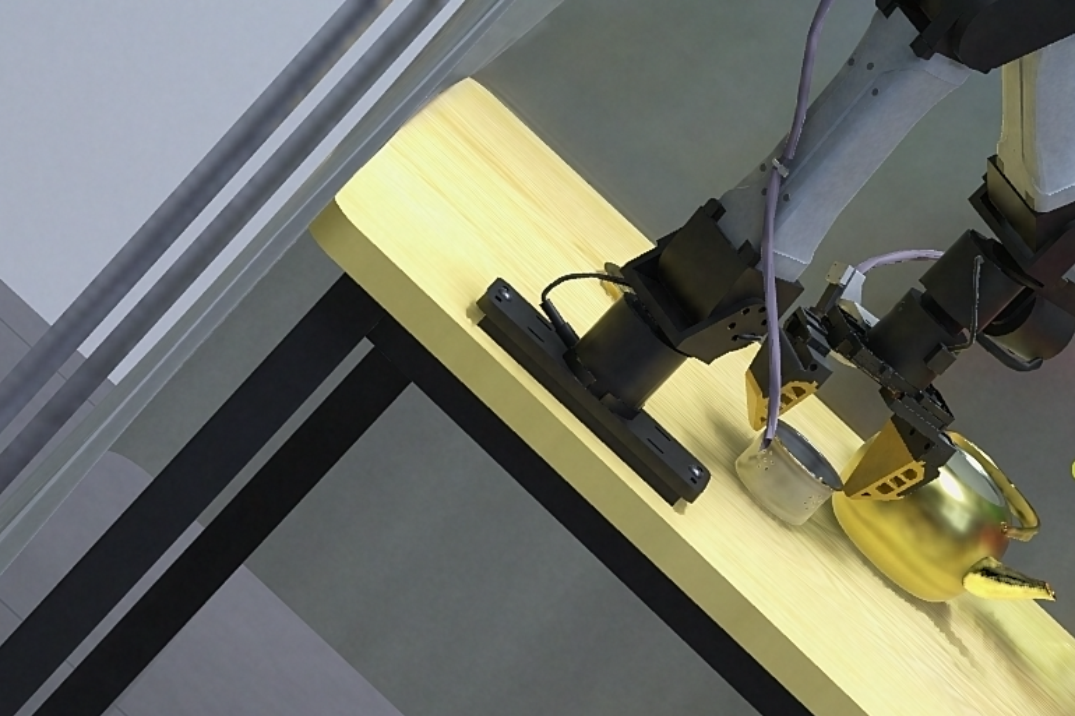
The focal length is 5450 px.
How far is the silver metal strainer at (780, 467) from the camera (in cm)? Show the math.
Physical size ~ 6.5 cm
Endpoints: (753, 441), (819, 506)
Size in the image = sqrt((819 - 753)**2 + (506 - 441)**2) = 93 px
Distance from the camera = focal length * physical size / size in the image = 5450 * 6.5 / 93 = 380.9 cm
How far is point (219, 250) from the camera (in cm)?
431.9
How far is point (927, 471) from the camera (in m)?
3.858
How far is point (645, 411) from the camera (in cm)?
373.0
